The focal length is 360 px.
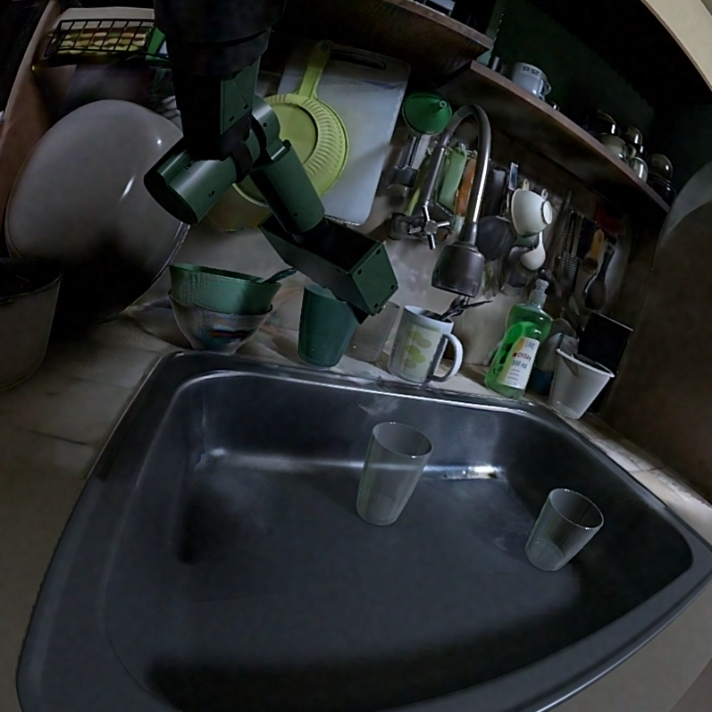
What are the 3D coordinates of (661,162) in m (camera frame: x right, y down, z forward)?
(0.669, -0.449, 0.519)

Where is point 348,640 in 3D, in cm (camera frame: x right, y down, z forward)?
(-1.2, 24.3, 24.4)

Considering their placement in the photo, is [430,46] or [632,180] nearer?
[430,46]

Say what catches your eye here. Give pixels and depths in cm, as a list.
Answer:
- clear drinking glass [406,463]: 35.7 cm
- teal plastic cup [338,328]: 46.1 cm
- metal sink [196,505]: 34.9 cm
- white cutting board [381,96]: 46.4 cm
- green dish soap bottle [509,383]: 58.4 cm

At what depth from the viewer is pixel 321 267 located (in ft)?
1.129

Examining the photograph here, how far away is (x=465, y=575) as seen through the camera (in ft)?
1.116

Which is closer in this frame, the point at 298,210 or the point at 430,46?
the point at 298,210

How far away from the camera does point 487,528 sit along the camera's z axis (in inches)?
16.80

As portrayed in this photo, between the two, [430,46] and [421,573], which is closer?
[421,573]

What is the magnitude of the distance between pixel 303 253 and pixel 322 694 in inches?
15.34

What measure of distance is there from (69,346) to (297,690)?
1.414 ft

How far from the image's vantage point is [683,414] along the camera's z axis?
43.4cm

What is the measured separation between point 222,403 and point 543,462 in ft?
1.637

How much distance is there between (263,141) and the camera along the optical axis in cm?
23.0

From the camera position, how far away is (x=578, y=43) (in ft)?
1.623

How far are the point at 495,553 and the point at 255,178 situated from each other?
0.479m

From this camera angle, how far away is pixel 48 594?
4.17 inches

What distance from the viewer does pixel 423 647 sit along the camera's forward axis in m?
0.246
